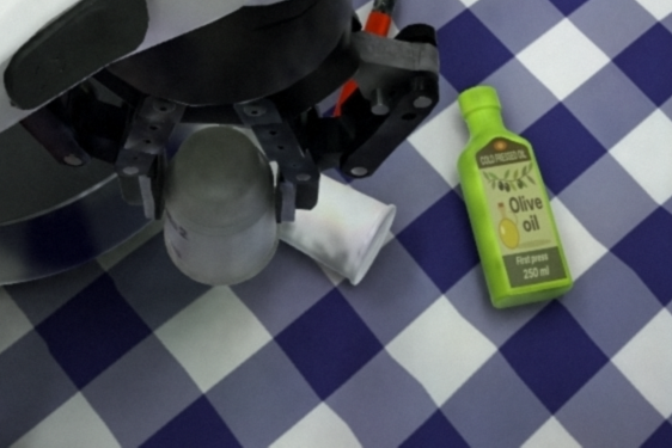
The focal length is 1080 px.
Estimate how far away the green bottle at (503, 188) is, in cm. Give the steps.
Real size ≈ 12.2 cm
Edge pixels: (476, 87), (535, 302)
Size in the image = sqrt((535 - 476)^2 + (302 - 87)^2) = 223 px
Depth = focal length * real size / size in the image = 1080 * 12.2 / 223 = 59.1 cm
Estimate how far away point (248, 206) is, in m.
0.376
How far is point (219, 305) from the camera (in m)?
0.563
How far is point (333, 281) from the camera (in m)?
0.574
